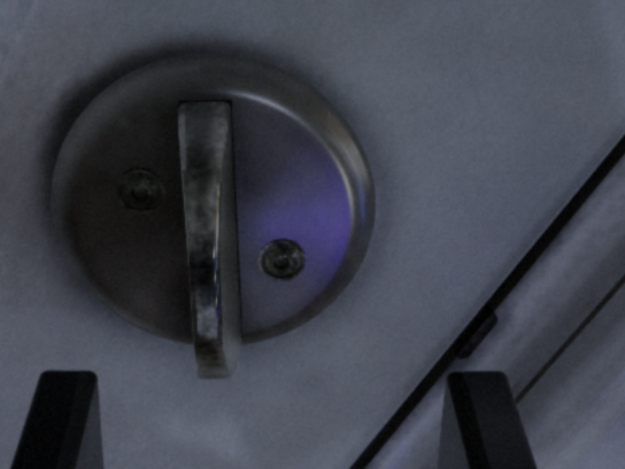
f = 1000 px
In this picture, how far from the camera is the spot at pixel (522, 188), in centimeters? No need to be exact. 20 centimeters from the camera.
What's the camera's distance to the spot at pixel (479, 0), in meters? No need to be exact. The spot at pixel (479, 0) sits about 0.18 meters away.
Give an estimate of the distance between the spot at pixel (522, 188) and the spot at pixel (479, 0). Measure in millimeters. Around 39 millimeters.
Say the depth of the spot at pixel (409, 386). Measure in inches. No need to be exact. Maybe 9 inches.
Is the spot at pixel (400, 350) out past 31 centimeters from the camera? No.
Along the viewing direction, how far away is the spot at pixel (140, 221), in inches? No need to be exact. The camera is 7 inches from the spot at pixel (140, 221).
